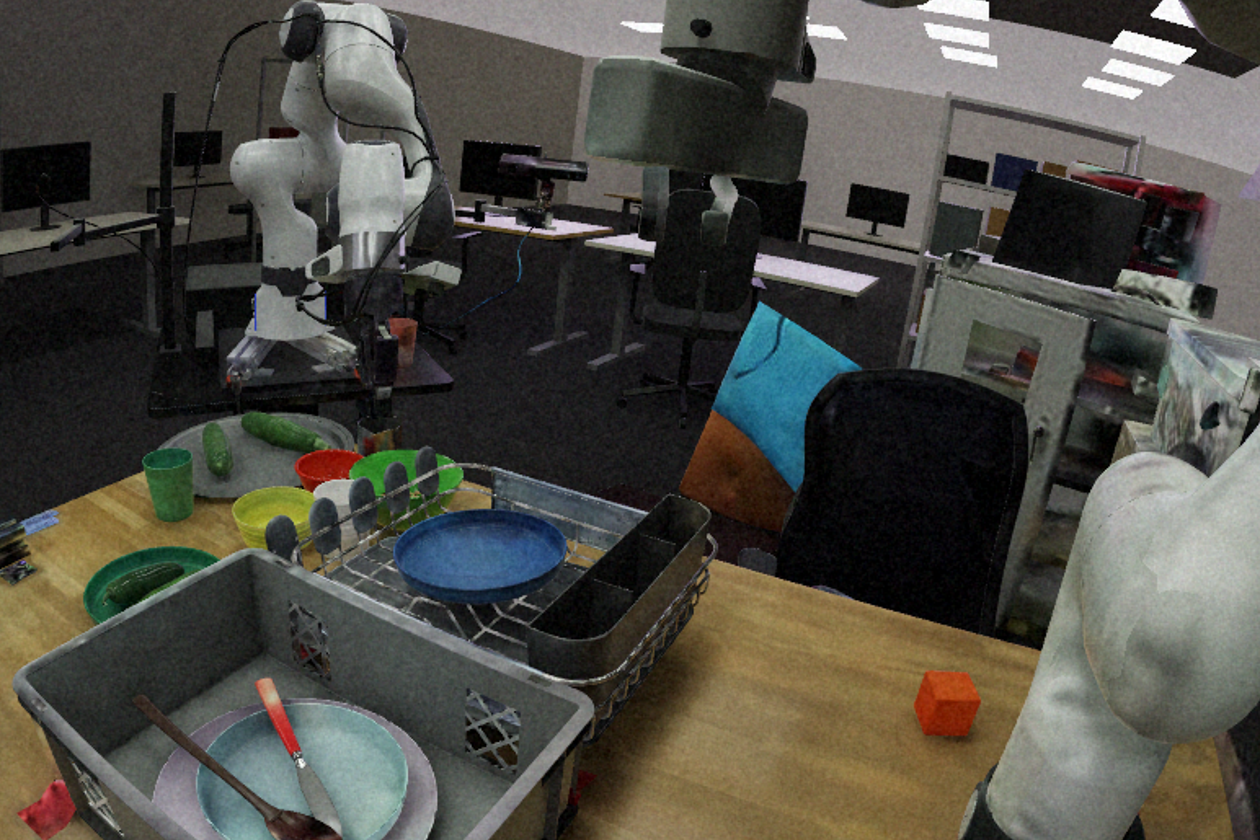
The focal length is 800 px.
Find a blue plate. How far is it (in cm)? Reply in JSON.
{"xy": [459, 542], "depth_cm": 86.6}
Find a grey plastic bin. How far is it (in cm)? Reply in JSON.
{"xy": [387, 654], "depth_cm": 65.3}
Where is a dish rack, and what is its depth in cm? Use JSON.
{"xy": [599, 524], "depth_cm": 93.5}
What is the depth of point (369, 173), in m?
0.893
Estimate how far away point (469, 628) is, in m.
0.803
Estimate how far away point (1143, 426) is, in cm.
192.0
